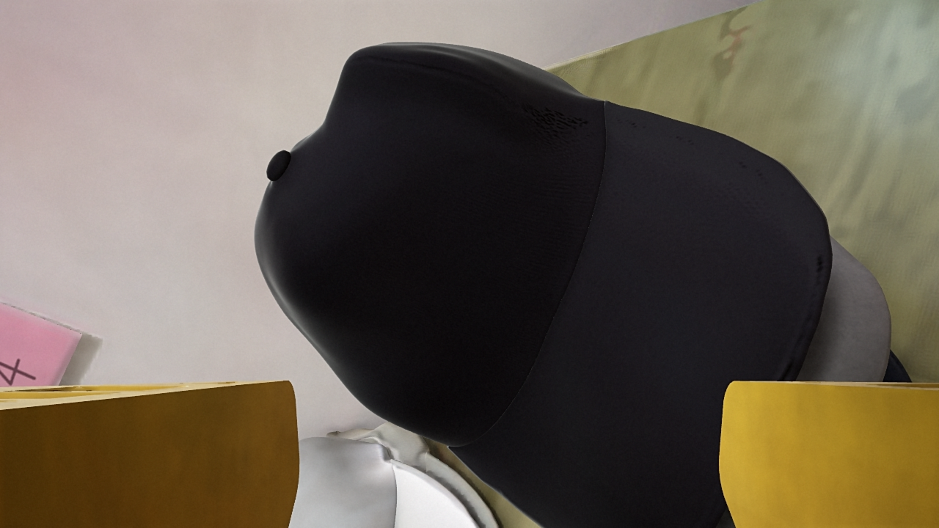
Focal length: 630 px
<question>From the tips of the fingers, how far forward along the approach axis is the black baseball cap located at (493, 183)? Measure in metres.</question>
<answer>Roughly 0.169 metres.</answer>
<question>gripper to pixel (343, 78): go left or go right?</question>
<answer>Left for pixel (343, 78).</answer>
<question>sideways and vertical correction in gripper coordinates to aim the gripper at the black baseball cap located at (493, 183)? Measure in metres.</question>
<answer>Move 0.004 metres right and 0.013 metres up.</answer>
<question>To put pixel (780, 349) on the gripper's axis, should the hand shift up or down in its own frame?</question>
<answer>It's down in the gripper's frame.</answer>
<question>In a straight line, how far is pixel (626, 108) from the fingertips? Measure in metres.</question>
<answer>About 0.202 metres.</answer>
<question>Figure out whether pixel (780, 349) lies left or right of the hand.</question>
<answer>right</answer>
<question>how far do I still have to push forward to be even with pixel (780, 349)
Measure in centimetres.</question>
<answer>About 8.4 centimetres along the axis.</answer>
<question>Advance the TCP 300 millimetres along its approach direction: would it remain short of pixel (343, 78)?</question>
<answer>No</answer>
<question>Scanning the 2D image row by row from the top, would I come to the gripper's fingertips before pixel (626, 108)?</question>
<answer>No.</answer>
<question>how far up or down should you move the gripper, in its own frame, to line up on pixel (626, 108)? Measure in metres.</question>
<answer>Shift 0.041 metres up.</answer>
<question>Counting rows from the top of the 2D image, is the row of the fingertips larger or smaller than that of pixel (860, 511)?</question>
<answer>The row number is smaller for the fingertips.</answer>
